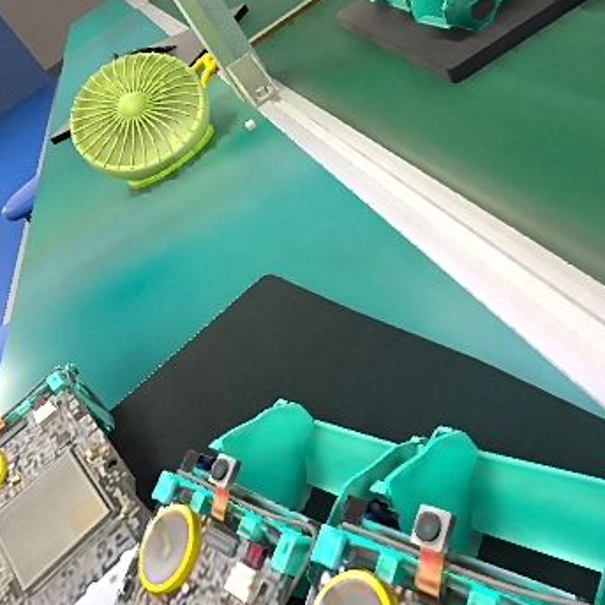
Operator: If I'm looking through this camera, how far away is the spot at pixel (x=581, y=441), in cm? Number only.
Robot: 20.7
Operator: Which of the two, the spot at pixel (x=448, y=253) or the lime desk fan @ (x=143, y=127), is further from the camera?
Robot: lime desk fan @ (x=143, y=127)
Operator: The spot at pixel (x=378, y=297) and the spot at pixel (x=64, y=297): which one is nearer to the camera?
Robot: spot at pixel (x=378, y=297)
